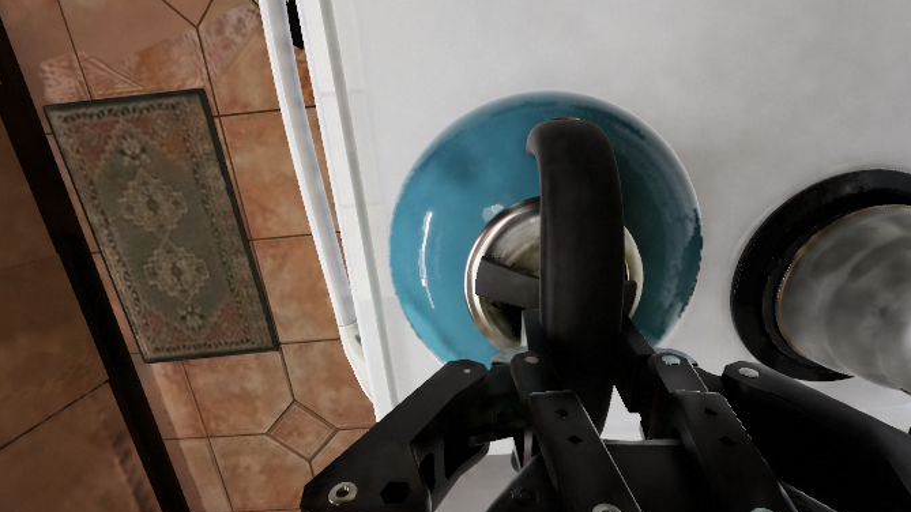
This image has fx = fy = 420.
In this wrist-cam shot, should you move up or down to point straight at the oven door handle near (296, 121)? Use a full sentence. In the camera picture, the jaws need to travel toward the oven door handle near (296, 121) by going up.
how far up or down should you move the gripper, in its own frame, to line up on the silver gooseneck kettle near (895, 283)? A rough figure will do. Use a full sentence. The up/down offset of the silver gooseneck kettle near (895, 283) from the tool axis, in gripper coordinates, is 2 cm down.
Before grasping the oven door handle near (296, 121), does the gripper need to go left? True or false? true
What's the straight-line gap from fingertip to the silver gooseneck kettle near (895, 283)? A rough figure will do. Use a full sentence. The gap from the gripper tips to the silver gooseneck kettle near (895, 283) is around 26 cm.
